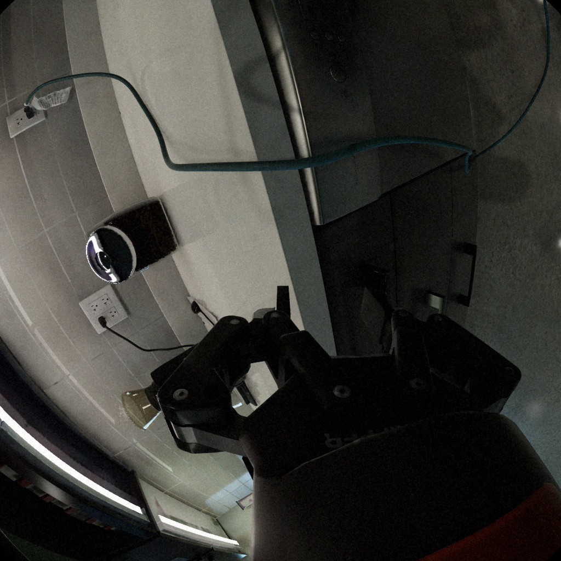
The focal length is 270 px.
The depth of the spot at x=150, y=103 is 13 in.
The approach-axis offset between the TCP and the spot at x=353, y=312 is 6 in.
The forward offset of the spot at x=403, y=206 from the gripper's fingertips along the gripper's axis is 9 in.
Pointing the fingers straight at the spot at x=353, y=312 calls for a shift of 3 in right and 4 in down.
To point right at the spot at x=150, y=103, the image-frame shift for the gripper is up.
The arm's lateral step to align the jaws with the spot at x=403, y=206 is 6 in right.
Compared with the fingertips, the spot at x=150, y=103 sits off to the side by 9 in left.
